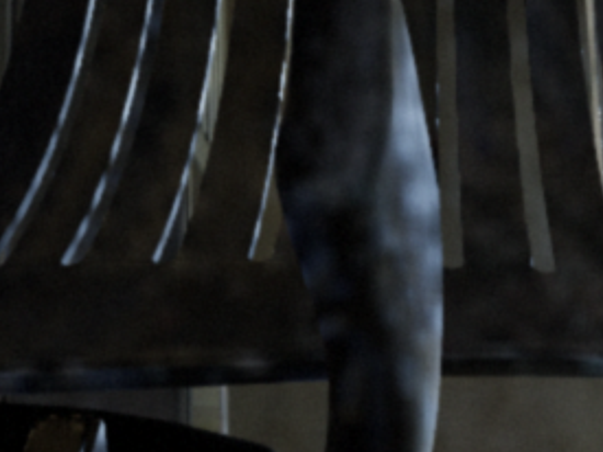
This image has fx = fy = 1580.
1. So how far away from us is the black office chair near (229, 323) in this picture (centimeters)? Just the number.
37.7
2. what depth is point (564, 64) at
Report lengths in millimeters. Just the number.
523
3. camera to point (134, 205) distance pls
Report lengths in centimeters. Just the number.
45.7
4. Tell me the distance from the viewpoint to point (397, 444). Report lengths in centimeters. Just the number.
27.0
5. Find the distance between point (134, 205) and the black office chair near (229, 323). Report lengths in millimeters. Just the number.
91
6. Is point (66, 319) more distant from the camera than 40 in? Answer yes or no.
no
